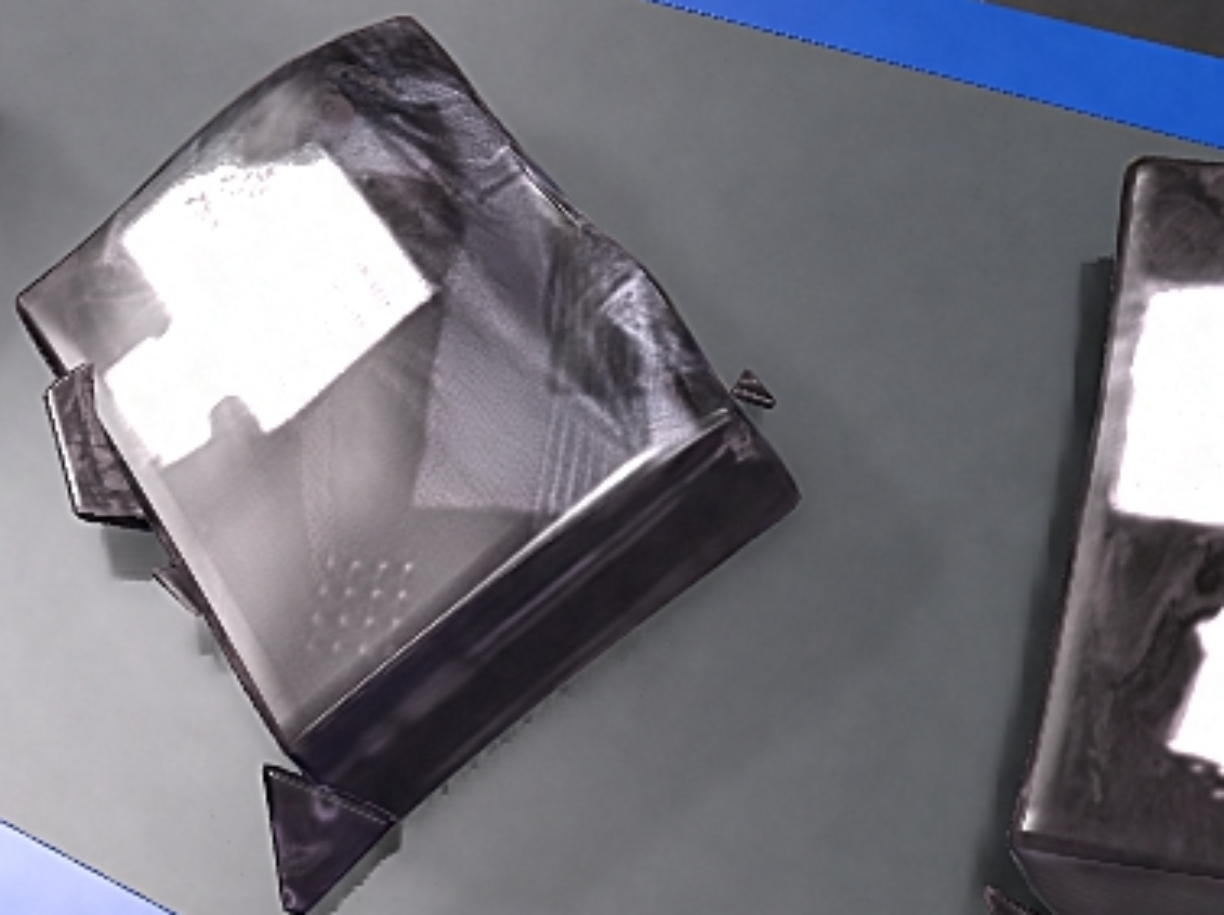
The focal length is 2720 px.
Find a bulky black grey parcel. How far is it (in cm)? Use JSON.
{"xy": [465, 335], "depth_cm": 118.1}
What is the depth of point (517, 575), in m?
1.132
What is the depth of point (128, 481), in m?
1.223
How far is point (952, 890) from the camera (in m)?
1.107
